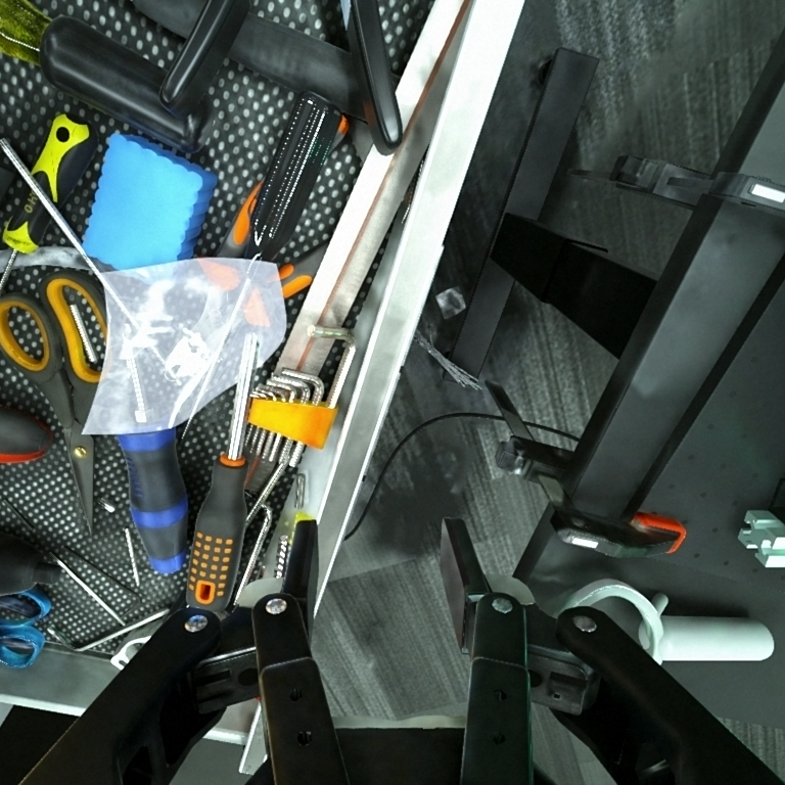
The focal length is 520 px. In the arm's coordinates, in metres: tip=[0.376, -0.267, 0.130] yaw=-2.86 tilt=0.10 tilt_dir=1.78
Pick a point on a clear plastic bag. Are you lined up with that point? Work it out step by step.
Clear plastic bag: at (182, 339)
Going straight down, the gripper lands at: (372, 406)
Gap right in the image ≈ -0.104 m
Gap up in the image ≈ 0.026 m
Image right, in the arm's axes = (cos(yaw), sin(yaw)) = (cos(-2.86), sin(-2.86)) = (-0.961, -0.278)
Image up, in the arm's axes = (-sin(yaw), cos(yaw)) = (0.278, -0.961)
Move = gap right × image right + gap up × image up = -0.104 × (-0.961, -0.278) + 0.026 × (0.278, -0.961) = (0.107, 0.004) m
New position = tip + move = (0.376, -0.267) + (0.107, 0.004) = (0.483, -0.263) m
Length of the move = √(0.107² + 0.004²) = 0.107 m
Lined up (within 0.02 m)? 0.107 ≥ 0.02, so no
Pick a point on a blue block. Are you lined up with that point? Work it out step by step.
Blue block: at (134, 216)
Going straight down, the gripper lands at: (372, 406)
Gap right in the image ≈ -0.117 m
Gap up in the image ≈ 0.091 m
Image right, in the arm's axes = (cos(yaw), sin(yaw)) = (cos(-2.86), sin(-2.86)) = (-0.961, -0.278)
Image up, in the arm's axes = (-sin(yaw), cos(yaw)) = (0.278, -0.961)
Move = gap right × image right + gap up × image up = -0.117 × (-0.961, -0.278) + 0.091 × (0.278, -0.961) = (0.138, -0.055) m
New position = tip + move = (0.376, -0.267) + (0.138, -0.055) = (0.514, -0.322) m
Length of the move = √(0.138² + (-0.055)²) = 0.149 m
Lined up (within 0.02 m)? 0.149 ≥ 0.02, so no
